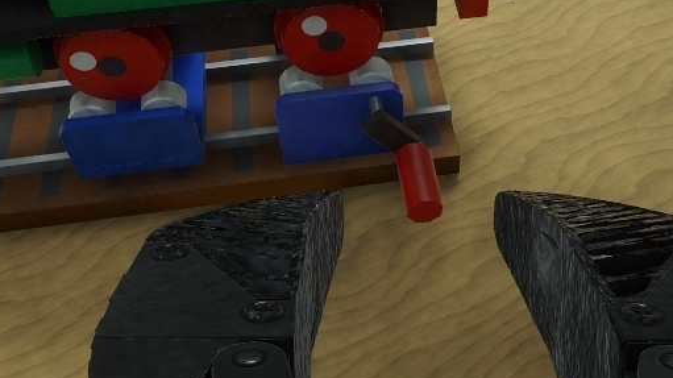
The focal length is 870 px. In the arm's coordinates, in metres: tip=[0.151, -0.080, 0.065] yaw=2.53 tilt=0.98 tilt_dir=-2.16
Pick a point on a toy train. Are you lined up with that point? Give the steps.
Toy train: pixel (308, 36)
Where the gripper would land if lowered vertically: (422, 374)
Error right in the image ≈ -0.030 m
Error up in the image ≈ 0.076 m
Image right, in the arm's axes = (cos(yaw), sin(yaw)) = (cos(2.53), sin(2.53)) = (-0.819, 0.574)
Image up, in the arm's axes = (-sin(yaw), cos(yaw)) = (-0.574, -0.819)
Move = error right · image right + error up · image up = -0.030 · (-0.819, 0.574) + 0.076 · (-0.574, -0.819) = (-0.019, -0.079) m
Goal = tip + move = (0.151, -0.080) + (-0.019, -0.079) = (0.132, -0.159) m
Distance to move = √((-0.019)² + (-0.079)²) = 0.081 m
Lined up (within 0.02 m)? 0.081 ≥ 0.02, so no
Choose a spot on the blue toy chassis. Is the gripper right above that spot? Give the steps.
Blue toy chassis: pixel (128, 135)
Where the gripper would land if lowered vertically: (422, 374)
Error right in the image ≈ -0.084 m
Error up in the image ≈ 0.061 m
Image right, in the arm's axes = (cos(yaw), sin(yaw)) = (cos(2.53), sin(2.53)) = (-0.819, 0.574)
Image up, in the arm's axes = (-sin(yaw), cos(yaw)) = (-0.574, -0.819)
Move = error right · image right + error up · image up = -0.084 · (-0.819, 0.574) + 0.061 · (-0.574, -0.819) = (0.034, -0.098) m
Goal = tip + move = (0.151, -0.080) + (0.034, -0.098) = (0.185, -0.178) m
Distance to move = √(0.034² + (-0.098)²) = 0.104 m
Lined up (within 0.02 m)? 0.104 ≥ 0.02, so no
